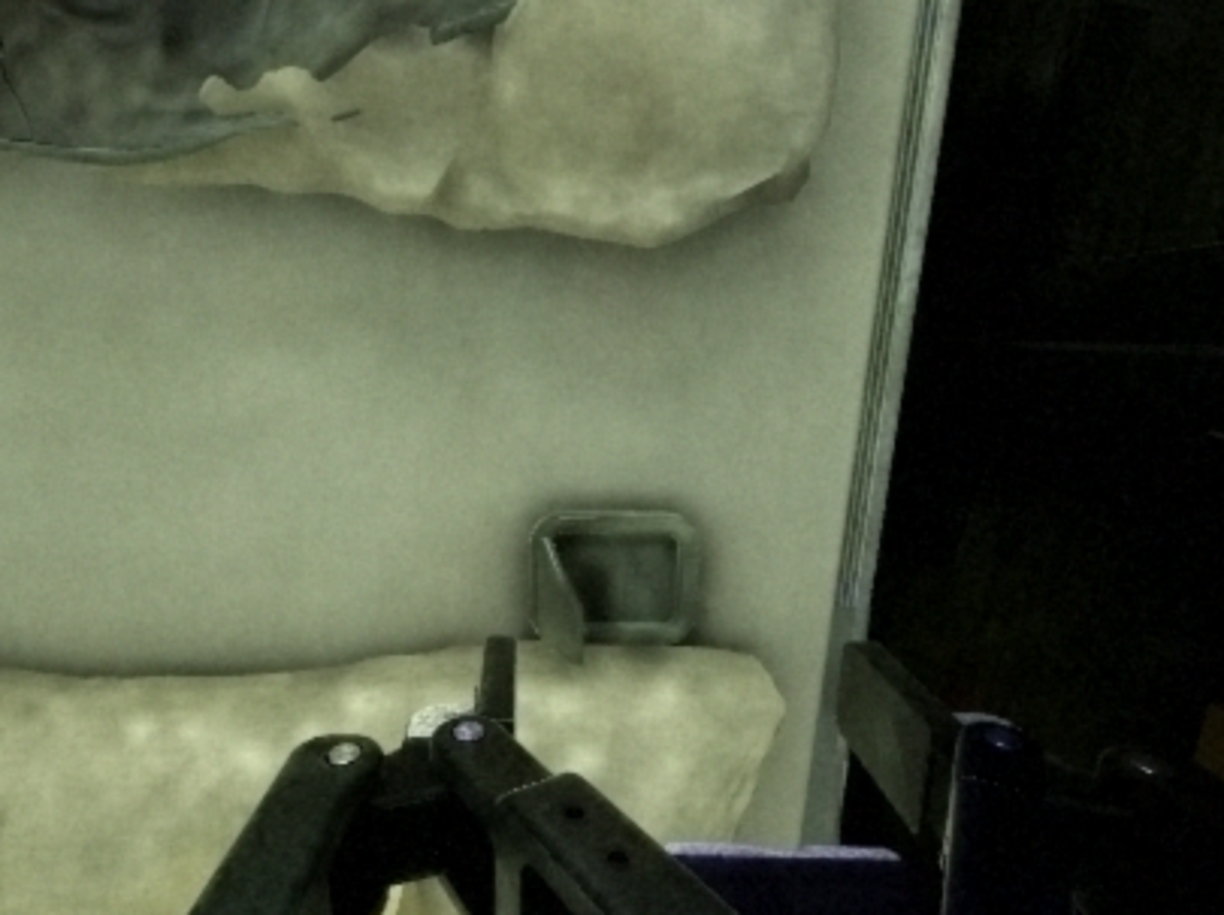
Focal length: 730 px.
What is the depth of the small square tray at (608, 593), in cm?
22.5
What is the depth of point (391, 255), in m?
0.213
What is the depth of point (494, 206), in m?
0.173
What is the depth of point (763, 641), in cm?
24.1
